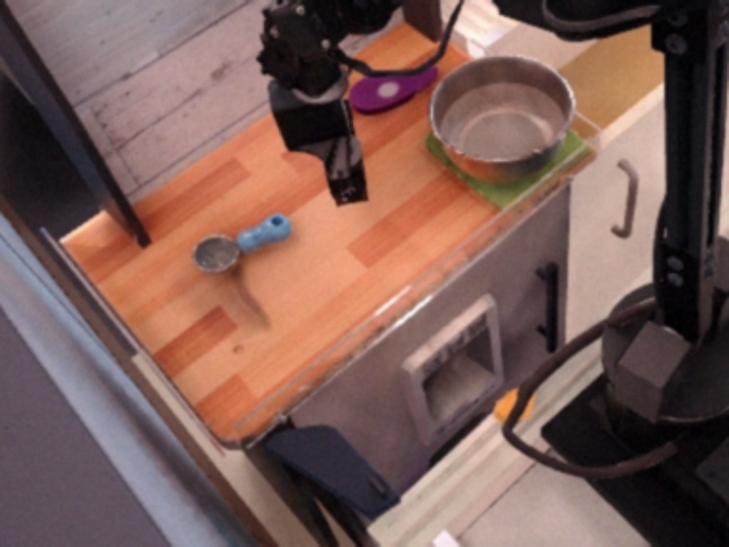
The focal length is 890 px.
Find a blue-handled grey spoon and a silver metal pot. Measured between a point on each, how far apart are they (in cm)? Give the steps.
Blue-handled grey spoon: pixel (221, 255), depth ~ 73.9 cm
Silver metal pot: pixel (488, 120), depth ~ 78.8 cm
Gap in the image plane ~ 25.4 cm
Depth gap = 78.8 - 73.9 = 4.9 cm
Total distance = sqrt(gap in the image plane**2 + depth gap**2) = sqrt(25.4**2 + 4.9**2) = 25.9 cm
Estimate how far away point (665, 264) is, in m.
0.475
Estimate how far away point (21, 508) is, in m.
0.400
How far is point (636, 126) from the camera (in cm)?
89.7
